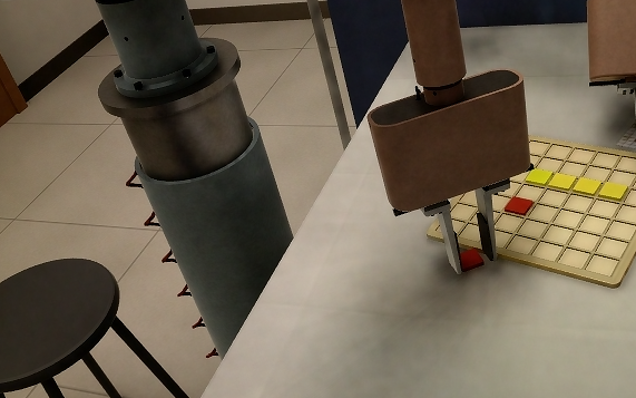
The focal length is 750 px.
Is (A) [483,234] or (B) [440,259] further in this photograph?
(B) [440,259]

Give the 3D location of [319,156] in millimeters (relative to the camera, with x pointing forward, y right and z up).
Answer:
(2468, 4, 140)

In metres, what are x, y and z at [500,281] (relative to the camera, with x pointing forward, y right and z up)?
(0.787, 0.194, -0.088)

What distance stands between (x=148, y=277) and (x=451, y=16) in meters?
1.673

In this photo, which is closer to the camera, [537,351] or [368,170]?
[537,351]

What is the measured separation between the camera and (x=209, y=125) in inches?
36.98

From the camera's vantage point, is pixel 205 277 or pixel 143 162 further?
pixel 205 277

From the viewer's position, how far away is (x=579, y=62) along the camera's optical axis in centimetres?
111.0

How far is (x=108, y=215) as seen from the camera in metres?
2.471

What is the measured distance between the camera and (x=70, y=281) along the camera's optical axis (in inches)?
56.60

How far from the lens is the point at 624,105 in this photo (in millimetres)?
995

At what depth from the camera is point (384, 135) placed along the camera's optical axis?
68.3 cm

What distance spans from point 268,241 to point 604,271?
0.471 m

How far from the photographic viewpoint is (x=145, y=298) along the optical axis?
2.086 metres

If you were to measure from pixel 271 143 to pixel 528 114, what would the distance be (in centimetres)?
164.3

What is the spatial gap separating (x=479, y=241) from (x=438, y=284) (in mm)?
75

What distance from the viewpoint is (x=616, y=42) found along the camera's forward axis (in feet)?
2.811
